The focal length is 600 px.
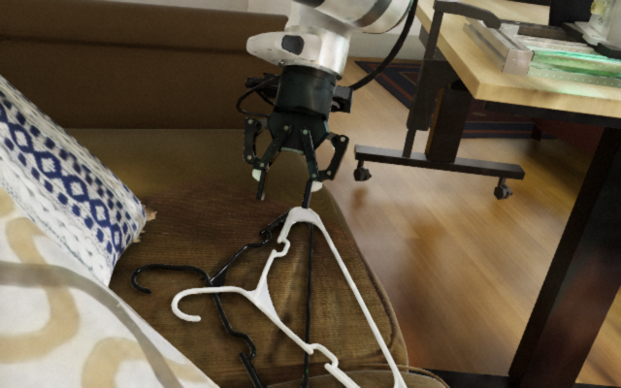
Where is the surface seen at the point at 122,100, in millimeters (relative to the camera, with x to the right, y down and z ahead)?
(-389, -194, 1235)

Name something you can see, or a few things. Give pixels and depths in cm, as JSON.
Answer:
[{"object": "white clothes hanger", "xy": [298, 213], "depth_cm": 93.2}, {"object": "black clothes hanger", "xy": [215, 279], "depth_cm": 77.9}]

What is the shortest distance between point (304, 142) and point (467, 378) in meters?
0.687

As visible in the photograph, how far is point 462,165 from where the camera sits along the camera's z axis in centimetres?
212.5

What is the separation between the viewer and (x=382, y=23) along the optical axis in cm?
71.6

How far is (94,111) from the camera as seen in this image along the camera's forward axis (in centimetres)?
122.6

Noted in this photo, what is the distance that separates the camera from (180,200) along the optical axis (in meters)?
0.949

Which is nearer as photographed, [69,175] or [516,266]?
[69,175]

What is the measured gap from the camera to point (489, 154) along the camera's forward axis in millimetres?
2597

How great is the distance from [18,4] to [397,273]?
3.781ft

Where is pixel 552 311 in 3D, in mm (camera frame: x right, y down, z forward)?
(435, 212, 1073)

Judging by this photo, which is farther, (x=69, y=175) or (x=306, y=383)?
(x=69, y=175)

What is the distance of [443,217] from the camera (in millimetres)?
2041

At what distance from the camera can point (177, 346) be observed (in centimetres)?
68.2

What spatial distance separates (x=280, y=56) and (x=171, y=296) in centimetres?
33.1

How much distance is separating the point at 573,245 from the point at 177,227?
66.0 centimetres

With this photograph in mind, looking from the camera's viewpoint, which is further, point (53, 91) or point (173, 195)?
point (53, 91)

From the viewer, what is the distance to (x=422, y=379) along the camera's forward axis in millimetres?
693
